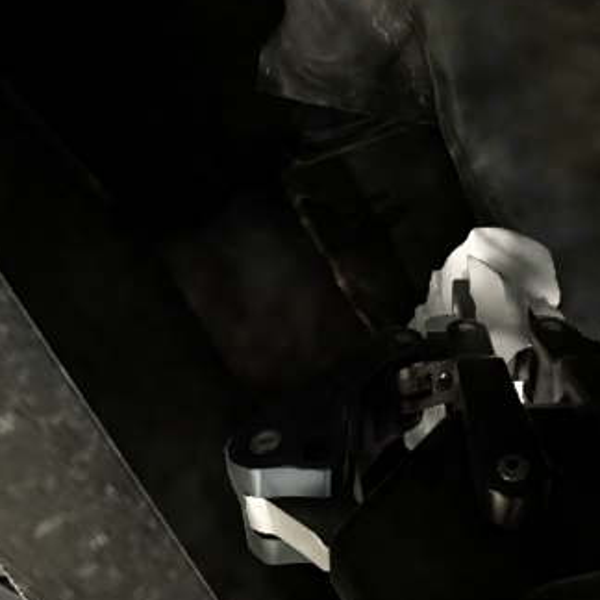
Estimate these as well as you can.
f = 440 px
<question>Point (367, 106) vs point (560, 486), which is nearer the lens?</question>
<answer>point (560, 486)</answer>
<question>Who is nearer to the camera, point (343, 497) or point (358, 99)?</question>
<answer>point (343, 497)</answer>
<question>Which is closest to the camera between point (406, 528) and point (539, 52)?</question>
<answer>point (406, 528)</answer>
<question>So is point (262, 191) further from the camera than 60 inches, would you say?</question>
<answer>no</answer>
